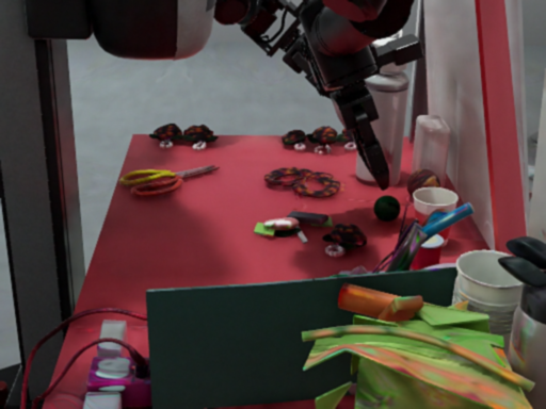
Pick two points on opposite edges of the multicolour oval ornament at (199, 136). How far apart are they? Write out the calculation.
Real size: about 5.2 cm
Opposite edges: (189, 126), (206, 144)
Apparent size = sqrt((206 - 189)^2 + (144 - 126)^2) = 25 px
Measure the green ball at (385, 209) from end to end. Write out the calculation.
Real size: about 4.5 cm
Opposite edges: (377, 218), (396, 199)
Apparent size = sqrt((396 - 377)^2 + (218 - 199)^2) = 27 px
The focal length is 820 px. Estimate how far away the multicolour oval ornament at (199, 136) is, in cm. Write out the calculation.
Distance = focal length * real size / apparent size = 820 * 5.2 / 25 = 170.6 cm
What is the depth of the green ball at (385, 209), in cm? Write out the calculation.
Distance = focal length * real size / apparent size = 820 * 4.5 / 27 = 136.7 cm
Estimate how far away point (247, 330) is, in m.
0.90
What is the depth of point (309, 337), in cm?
73.9
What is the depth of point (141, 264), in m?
1.23
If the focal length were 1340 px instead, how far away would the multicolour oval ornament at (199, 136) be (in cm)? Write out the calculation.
Distance = focal length * real size / apparent size = 1340 * 5.2 / 25 = 278.7 cm
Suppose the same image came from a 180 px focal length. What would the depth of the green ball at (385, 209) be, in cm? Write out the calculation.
Distance = focal length * real size / apparent size = 180 * 4.5 / 27 = 30.0 cm
